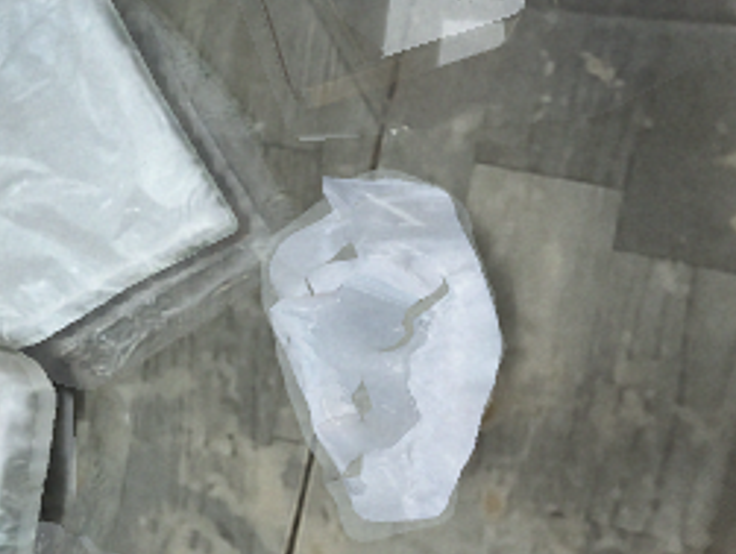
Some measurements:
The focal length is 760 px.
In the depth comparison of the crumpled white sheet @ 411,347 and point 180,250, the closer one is the crumpled white sheet @ 411,347.
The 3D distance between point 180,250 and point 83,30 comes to 5.2 in.
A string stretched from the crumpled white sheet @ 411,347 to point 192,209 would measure 6.3 in.
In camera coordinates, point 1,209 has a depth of 16.3 in.
